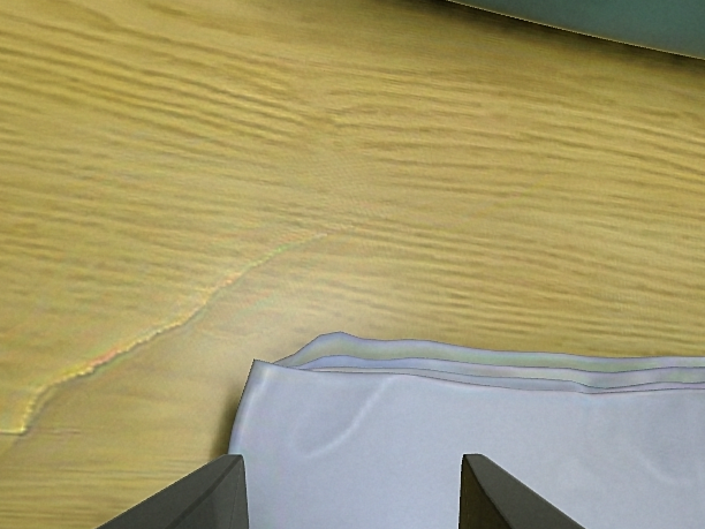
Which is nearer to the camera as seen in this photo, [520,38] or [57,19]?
[57,19]

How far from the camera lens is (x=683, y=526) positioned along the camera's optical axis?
0.202 metres

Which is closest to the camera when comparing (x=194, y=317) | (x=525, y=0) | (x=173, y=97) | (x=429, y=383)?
(x=429, y=383)

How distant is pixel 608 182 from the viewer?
0.283m

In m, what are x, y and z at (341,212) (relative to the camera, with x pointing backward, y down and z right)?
(-0.252, -0.018, -0.004)

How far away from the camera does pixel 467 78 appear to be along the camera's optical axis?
286mm

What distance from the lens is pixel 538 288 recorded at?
0.847 ft

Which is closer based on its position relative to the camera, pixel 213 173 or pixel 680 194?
pixel 213 173

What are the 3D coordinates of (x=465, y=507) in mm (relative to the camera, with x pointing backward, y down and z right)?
(-90, 31, 14)

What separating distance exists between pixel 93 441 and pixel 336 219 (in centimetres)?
10.4

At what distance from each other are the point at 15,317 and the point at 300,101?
0.394 ft

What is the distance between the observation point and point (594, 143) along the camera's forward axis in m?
0.289

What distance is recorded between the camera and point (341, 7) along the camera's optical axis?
0.937ft

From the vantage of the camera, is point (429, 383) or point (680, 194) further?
point (680, 194)

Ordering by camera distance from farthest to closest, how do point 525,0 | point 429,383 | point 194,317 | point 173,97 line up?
point 525,0 → point 173,97 → point 194,317 → point 429,383

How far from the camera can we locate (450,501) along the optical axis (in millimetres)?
193

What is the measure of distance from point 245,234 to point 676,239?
16.8 cm

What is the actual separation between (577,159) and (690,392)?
0.106m

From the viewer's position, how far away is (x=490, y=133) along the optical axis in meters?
0.279

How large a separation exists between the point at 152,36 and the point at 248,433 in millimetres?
152

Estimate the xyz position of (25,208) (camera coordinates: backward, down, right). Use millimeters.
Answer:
(-229, -18, -102)

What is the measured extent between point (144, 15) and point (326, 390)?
0.515 feet

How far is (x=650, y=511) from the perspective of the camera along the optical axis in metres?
0.203
